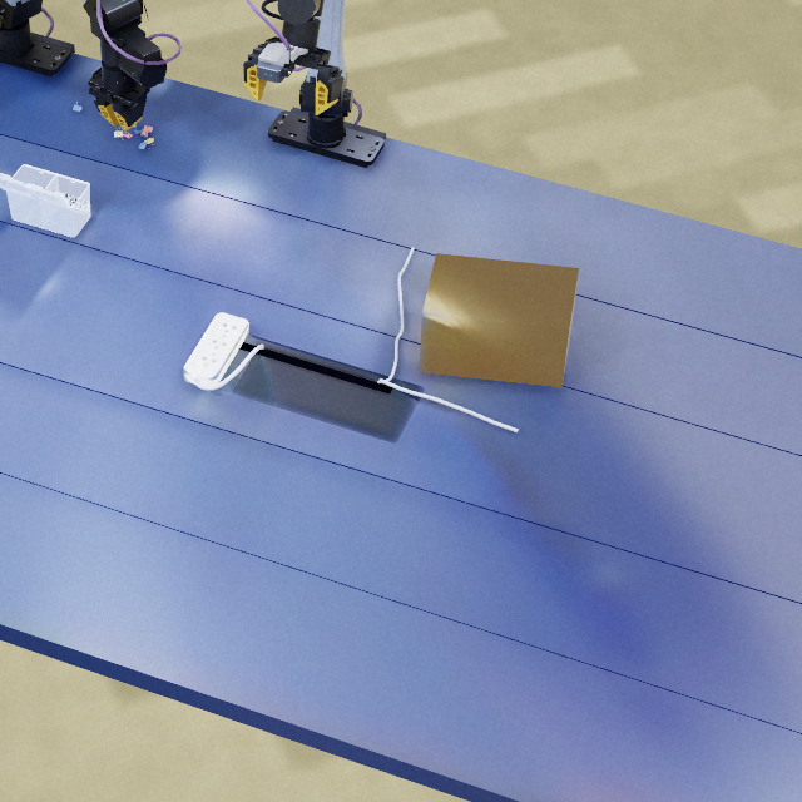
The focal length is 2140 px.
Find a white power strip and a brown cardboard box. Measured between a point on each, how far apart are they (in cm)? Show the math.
White power strip: at (216, 348), depth ≈ 338.7 cm
Brown cardboard box: at (469, 305), depth ≈ 331.9 cm
Difference in the image plane ≈ 40.4 cm
Depth difference = 338.7 - 331.9 = 6.8 cm
Distance = √(difference in the image plane² + depth difference²) = √(40.4² + 6.8²) = 41.0 cm
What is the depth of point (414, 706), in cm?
295.6
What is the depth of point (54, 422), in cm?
329.9
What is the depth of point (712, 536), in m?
3.18
